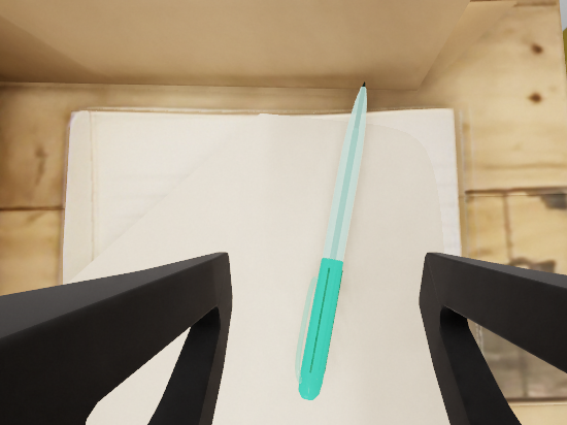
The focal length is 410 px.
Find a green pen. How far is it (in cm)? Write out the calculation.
Pixel: (318, 358)
Opposite edges: (303, 398), (358, 94)
Span in pixels = √((358 − 303)² + (398 − 94)²) = 309 px
Real span ≈ 14.1 cm
Distance from the camera = focal length × real span ÷ span in pixels = 410 × 14.1 ÷ 309 = 18.7 cm
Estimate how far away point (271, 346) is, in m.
0.190
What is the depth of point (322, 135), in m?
0.197
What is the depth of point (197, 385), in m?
0.075
